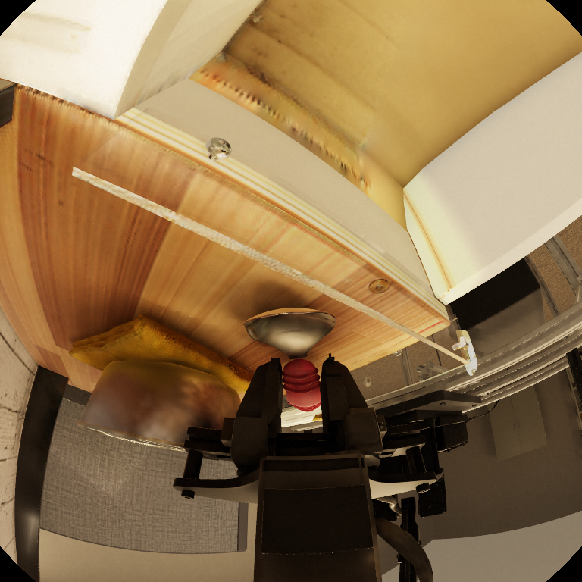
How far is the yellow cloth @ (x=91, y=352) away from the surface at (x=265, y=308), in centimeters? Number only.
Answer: 11.7
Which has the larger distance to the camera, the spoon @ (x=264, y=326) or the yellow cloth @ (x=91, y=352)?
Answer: yellow cloth
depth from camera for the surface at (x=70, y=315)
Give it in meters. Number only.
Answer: 0.115
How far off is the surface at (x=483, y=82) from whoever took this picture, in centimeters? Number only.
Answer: 9.9
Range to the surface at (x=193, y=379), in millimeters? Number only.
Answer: 131
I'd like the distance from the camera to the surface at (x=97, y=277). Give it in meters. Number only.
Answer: 0.090
